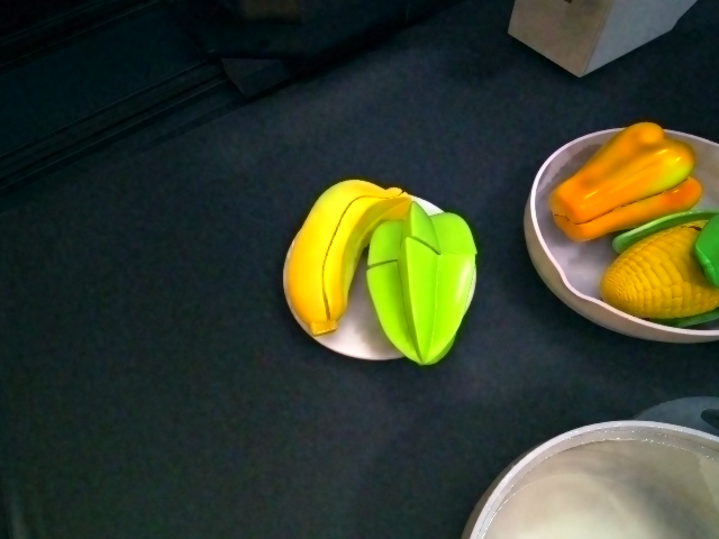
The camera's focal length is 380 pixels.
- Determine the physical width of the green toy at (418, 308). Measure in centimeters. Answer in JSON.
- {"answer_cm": 4}
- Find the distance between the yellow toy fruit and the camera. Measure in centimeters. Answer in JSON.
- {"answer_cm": 18}
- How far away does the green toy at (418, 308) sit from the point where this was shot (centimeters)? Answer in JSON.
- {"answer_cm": 15}
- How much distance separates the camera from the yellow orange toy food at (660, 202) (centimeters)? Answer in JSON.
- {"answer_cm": 18}
